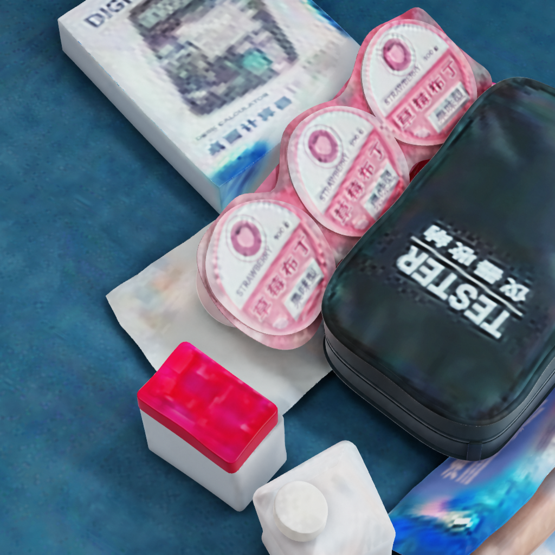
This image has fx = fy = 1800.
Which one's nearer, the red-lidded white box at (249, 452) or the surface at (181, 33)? the red-lidded white box at (249, 452)
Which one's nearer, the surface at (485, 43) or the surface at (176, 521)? the surface at (176, 521)
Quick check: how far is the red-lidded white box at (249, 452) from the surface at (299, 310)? about 9.1 cm
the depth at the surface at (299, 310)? about 94.9 cm
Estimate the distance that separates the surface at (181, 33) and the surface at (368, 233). about 18.8 cm
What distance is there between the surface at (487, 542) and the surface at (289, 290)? about 16.7 cm
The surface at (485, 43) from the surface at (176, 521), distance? about 35.6 cm
